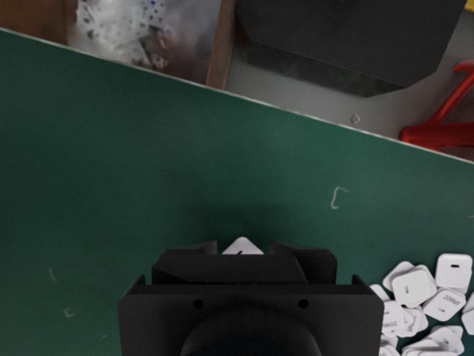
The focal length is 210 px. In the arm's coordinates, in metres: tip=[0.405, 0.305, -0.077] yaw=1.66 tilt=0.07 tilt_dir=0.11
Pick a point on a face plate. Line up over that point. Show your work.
Face plate: pixel (437, 335)
Spot straight below the gripper: (242, 244)
Gap right in the image ≈ 0.189 m
Gap up in the image ≈ -0.095 m
Image right, in the arm's axes = (cos(yaw), sin(yaw)) = (cos(1.66), sin(1.66)) = (-0.089, 0.996)
Image up, in the arm's axes = (-sin(yaw), cos(yaw)) = (-0.996, -0.089)
Move = gap right × image right + gap up × image up = 0.189 × (-0.089, 0.996) + (-0.095) × (-0.996, -0.089) = (0.078, 0.197) m
Goal = tip + move = (0.405, 0.305) + (0.078, 0.197) = (0.483, 0.502) m
Length of the move = √(0.078² + 0.197²) = 0.212 m
Lined up before the move (within 0.02 m)? 0.212 ≥ 0.02, so no
